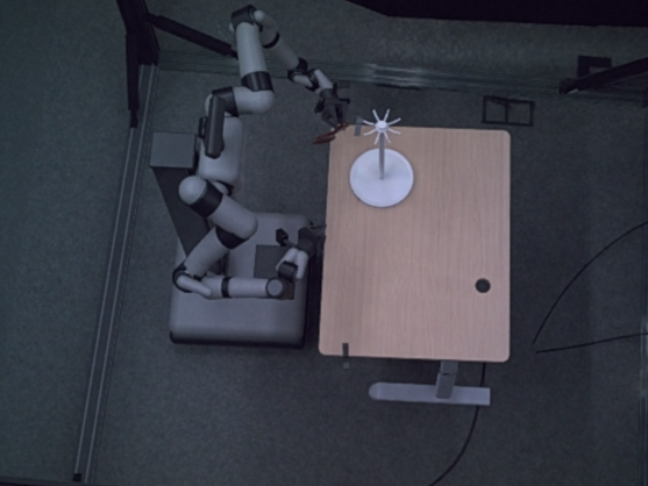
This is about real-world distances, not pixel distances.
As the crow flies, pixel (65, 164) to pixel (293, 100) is 0.91 m.
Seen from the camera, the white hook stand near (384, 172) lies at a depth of 4.38 m.
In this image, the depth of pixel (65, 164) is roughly 5.17 m.
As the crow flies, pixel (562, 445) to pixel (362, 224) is 1.11 m.
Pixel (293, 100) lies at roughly 5.23 m from the camera.
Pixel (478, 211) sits 4.38 m from the camera.
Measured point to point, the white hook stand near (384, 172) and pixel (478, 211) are 0.33 m apart.
